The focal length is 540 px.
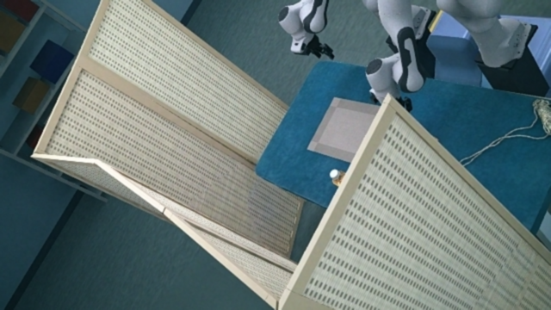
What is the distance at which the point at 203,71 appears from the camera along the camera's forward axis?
2914mm

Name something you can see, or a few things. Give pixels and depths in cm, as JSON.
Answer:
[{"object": "rope", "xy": [545, 108], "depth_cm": 192.3}]

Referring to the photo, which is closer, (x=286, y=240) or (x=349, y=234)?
(x=349, y=234)

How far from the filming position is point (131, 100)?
8.284ft

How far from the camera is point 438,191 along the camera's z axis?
132.6 centimetres

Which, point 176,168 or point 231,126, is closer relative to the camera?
point 176,168

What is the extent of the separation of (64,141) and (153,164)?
46.3 cm

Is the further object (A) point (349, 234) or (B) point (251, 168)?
(B) point (251, 168)

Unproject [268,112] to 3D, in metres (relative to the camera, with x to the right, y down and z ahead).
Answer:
(-0.045, -0.260, 3.300)

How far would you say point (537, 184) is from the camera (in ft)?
6.112

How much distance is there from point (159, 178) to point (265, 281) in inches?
58.14

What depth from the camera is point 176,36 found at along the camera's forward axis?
2.790 m

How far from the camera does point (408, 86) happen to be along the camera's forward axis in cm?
193.1

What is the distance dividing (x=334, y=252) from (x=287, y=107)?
93.62 inches

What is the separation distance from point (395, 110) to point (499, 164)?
103.2 cm

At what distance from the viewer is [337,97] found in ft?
8.771

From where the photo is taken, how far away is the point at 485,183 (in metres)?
1.985

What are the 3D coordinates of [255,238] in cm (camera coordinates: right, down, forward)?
(-11.6, 47.8, 311.1)
